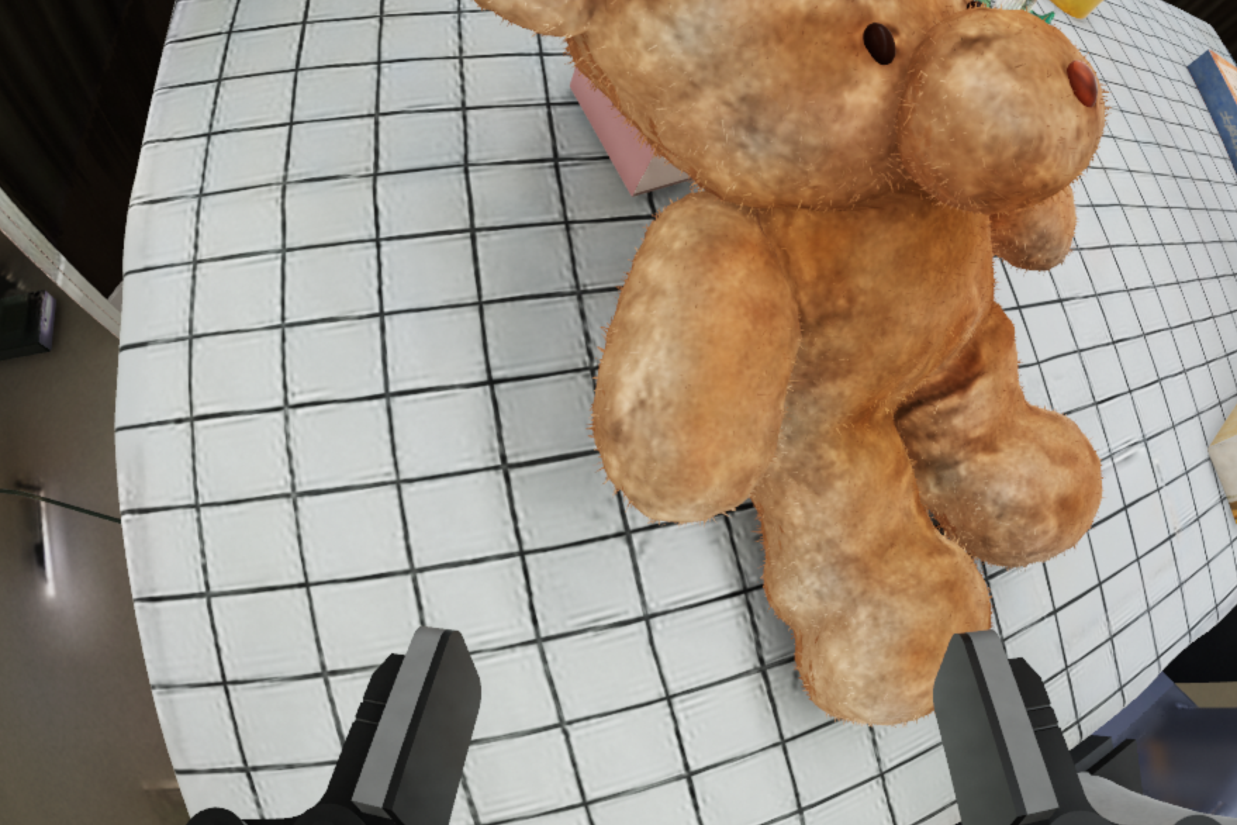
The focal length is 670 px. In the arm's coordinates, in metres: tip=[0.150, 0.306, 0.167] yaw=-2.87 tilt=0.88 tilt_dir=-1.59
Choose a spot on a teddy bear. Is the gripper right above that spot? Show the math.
Teddy bear: at (849, 294)
Going straight down, the gripper lands at: (574, 609)
Error right in the image ≈ 0.067 m
Error up in the image ≈ 0.103 m
Image right, in the arm's axes = (cos(yaw), sin(yaw)) = (cos(-2.87), sin(-2.87)) = (-0.963, -0.268)
Image up, in the arm's axes = (-sin(yaw), cos(yaw)) = (0.268, -0.963)
Move = error right · image right + error up · image up = 0.067 · (-0.963, -0.268) + 0.103 · (0.268, -0.963) = (-0.037, -0.117) m
Goal = tip + move = (0.150, 0.306) + (-0.037, -0.117) = (0.113, 0.189) m
Length of the move = √((-0.037)² + (-0.117)²) = 0.123 m
Lined up (within 0.02 m)? 0.123 ≥ 0.02, so no
